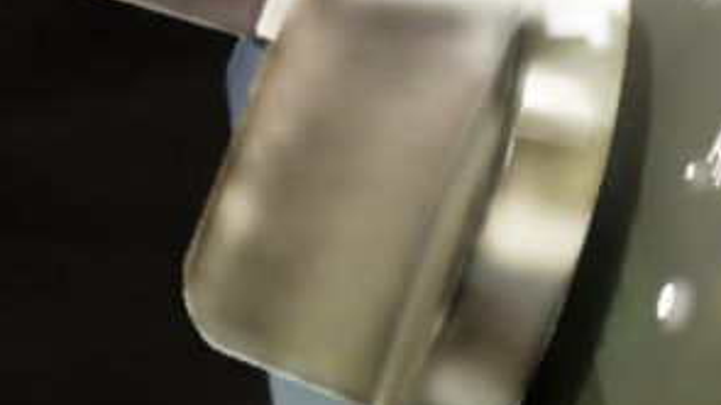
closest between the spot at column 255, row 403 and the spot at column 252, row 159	the spot at column 252, row 159
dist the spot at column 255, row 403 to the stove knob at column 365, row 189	10.5 inches
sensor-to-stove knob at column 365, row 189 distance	21.9 inches
